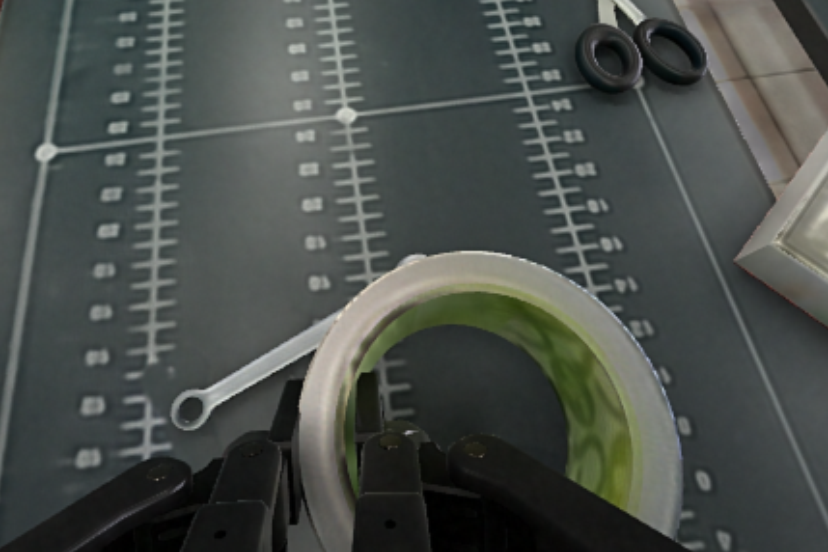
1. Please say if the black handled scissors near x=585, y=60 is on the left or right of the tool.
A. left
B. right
B
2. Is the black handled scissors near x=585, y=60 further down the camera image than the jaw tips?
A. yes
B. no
B
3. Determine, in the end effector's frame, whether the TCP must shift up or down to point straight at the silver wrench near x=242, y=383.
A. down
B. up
A
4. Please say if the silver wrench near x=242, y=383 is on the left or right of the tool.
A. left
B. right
A
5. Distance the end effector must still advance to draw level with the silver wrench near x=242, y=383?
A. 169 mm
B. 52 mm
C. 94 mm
B
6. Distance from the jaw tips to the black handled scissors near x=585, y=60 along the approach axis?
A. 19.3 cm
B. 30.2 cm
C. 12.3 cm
C
